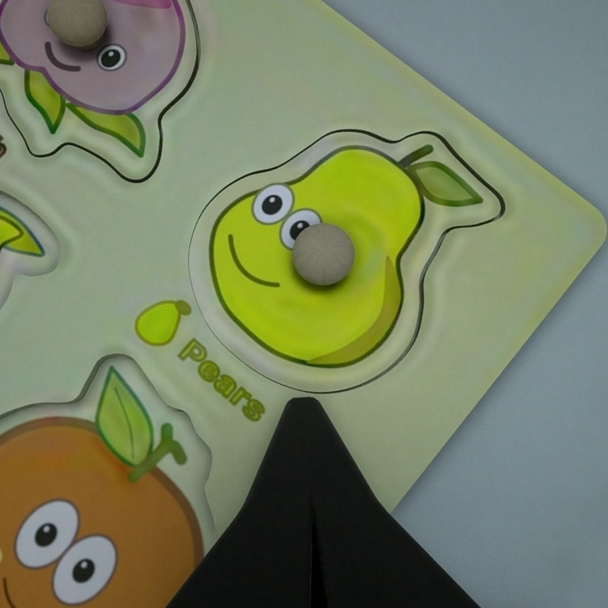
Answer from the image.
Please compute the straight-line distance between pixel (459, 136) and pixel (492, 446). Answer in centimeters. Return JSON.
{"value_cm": 6.5}
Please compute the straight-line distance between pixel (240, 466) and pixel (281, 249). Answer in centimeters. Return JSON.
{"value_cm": 4.4}
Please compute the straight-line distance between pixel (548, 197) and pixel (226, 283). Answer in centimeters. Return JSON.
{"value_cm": 6.9}
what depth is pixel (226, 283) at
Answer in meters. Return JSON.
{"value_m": 0.138}
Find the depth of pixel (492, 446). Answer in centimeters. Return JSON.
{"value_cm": 14.0}
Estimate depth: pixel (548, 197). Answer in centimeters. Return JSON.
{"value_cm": 14.4}
